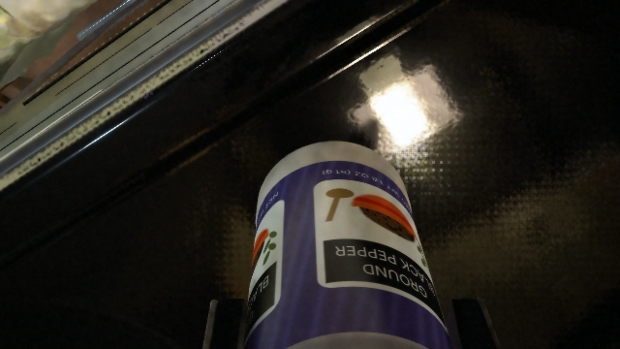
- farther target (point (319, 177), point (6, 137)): point (6, 137)
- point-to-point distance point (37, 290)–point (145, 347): 51 millimeters
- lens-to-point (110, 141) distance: 205 millimeters
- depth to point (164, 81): 199 millimeters
